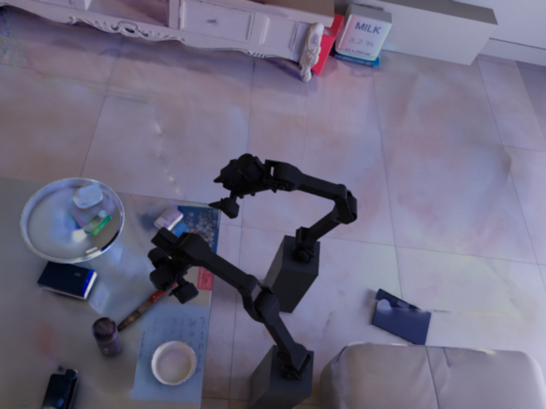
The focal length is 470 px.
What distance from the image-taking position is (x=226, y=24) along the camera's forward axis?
8.635 feet

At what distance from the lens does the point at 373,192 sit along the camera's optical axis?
2.54 m

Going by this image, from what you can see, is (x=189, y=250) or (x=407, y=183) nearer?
(x=189, y=250)

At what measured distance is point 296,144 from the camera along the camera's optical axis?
102.62 inches

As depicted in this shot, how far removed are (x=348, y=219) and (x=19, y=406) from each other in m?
1.07

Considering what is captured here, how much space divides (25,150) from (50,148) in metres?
0.11

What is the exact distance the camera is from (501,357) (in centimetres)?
173.7

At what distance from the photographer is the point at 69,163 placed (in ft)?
7.42

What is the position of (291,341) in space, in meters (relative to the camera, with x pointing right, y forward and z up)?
(0.056, 1.377, -0.404)

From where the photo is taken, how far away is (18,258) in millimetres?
1500

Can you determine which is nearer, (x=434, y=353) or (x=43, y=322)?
(x=43, y=322)

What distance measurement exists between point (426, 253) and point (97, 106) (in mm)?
1887

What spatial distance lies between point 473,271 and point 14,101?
8.222 feet

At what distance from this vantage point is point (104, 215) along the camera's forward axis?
1522 mm

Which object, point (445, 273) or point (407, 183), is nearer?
point (445, 273)

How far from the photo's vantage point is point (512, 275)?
2427mm

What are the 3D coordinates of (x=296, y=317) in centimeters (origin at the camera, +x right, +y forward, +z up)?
(10.6, 207.6, -50.5)
